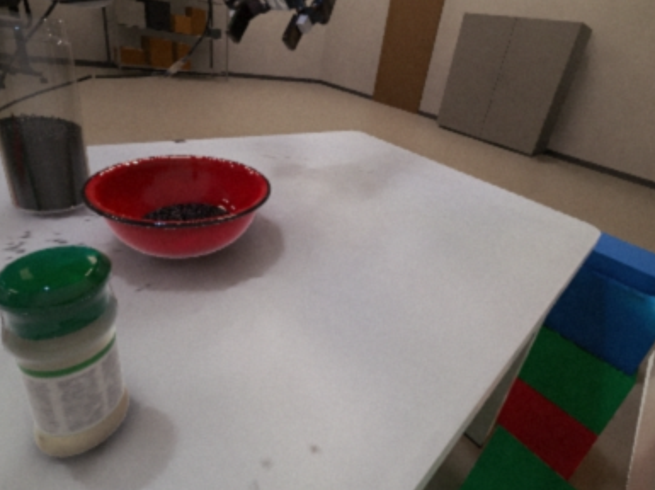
The green capped spice bottle at (62, 417) sits 18.7 cm from the camera.
Depth comparison of pixel (429, 439) and the clear jar at (50, 119): the farther is the clear jar at (50, 119).
By my estimate, pixel (208, 177) is 40.2 cm from the camera.
The distance between the camera and the red bowl at (181, 177) comes out to 39.6 cm.
The z-distance from the camera to pixel (524, 397) is 76.3 cm.
In this image, the depth of pixel (24, 482) is roughly 19.4 cm.
